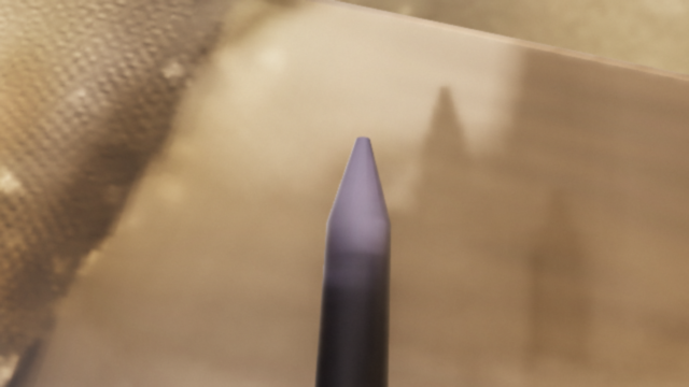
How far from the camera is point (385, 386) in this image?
95mm

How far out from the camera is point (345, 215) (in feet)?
0.326

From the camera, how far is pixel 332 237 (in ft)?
0.327

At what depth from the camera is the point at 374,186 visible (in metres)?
0.102

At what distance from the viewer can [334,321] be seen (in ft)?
0.314

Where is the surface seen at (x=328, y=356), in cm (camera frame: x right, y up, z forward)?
(-0.2, -2.0, 9.5)

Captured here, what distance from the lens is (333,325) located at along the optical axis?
0.314ft

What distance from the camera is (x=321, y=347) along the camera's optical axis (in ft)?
0.316

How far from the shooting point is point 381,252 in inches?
3.88

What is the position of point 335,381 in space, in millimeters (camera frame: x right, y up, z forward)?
(-1, -23, 93)

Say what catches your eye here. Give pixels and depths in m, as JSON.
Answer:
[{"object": "dark pen", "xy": [360, 285], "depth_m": 0.096}]
